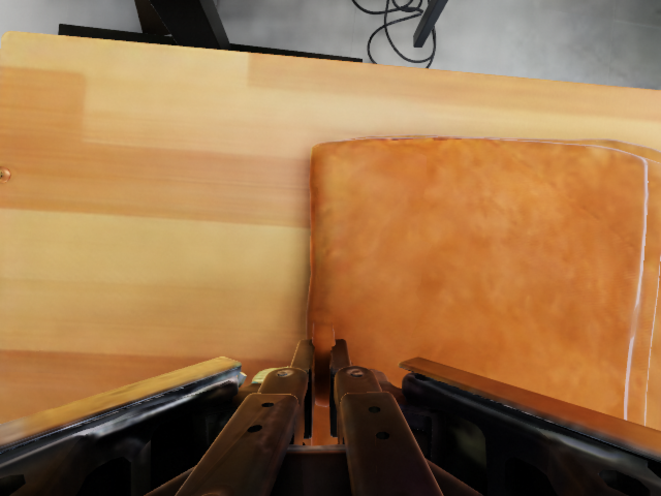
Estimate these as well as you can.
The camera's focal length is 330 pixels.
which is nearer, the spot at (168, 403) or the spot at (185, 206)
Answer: The spot at (168, 403) is nearer.
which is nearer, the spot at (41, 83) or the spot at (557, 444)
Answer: The spot at (557, 444) is nearer.
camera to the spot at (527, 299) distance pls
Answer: Maybe 14.9 cm.
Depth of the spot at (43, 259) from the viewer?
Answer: It's roughly 14.4 cm from the lens.
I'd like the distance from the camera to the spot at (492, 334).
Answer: Somewhere near 14.8 cm.
